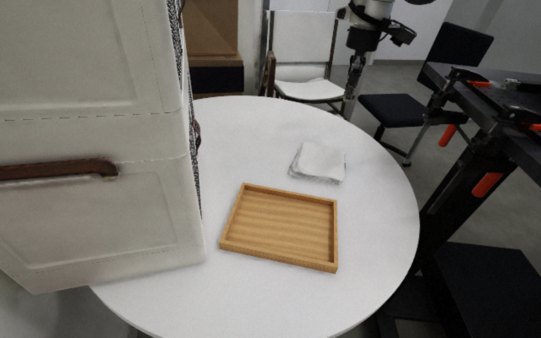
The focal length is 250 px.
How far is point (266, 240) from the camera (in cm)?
54.2
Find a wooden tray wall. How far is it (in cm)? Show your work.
Pixel: (265, 191)
Opposite edges: (245, 186), (332, 203)
Size in the image = √((332 - 245)² + (203 - 186)²) = 89 px
True size ≈ 22.2 cm
Distance from the camera = focal length · true size / size in the image = 250 · 22.2 / 89 = 62.4 cm
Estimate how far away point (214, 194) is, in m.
0.639
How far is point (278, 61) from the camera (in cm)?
164.8
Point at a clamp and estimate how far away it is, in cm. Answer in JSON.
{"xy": [484, 162], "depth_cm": 52.0}
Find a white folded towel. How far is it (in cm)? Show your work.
Pixel: (321, 157)
Opposite edges: (294, 157), (345, 168)
Size in the image = √((345 - 294)² + (168 - 157)²) = 52 px
True size ≈ 15.3 cm
Distance from the camera = focal length · true size / size in the image = 250 · 15.3 / 52 = 73.6 cm
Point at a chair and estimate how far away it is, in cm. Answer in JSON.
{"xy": [298, 39], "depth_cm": 159.6}
